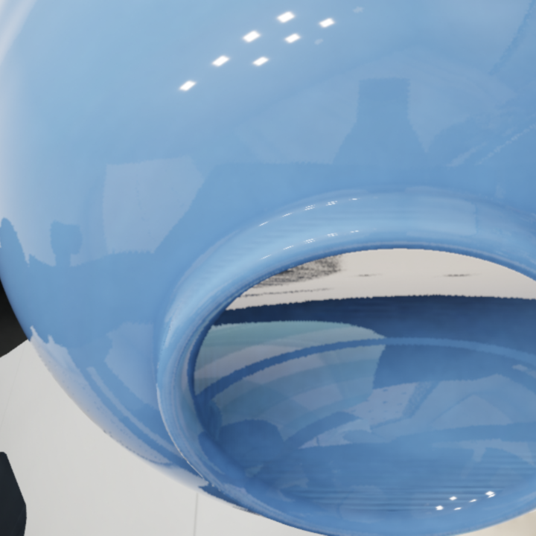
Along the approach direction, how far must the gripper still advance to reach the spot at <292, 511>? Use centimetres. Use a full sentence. The axial distance from the jaws to the spot at <292, 511> is 1.3 cm.
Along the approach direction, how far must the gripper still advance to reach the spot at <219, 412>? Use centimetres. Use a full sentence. The axial distance from the jaws to the spot at <219, 412> is 1.5 cm.
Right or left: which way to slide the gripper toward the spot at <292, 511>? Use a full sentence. With respect to the fingers, the spot at <292, 511> is located on the left.
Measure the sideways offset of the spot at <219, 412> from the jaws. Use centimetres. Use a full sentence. The lateral shift required before the jaws line up with the spot at <219, 412> is 2.0 cm left.
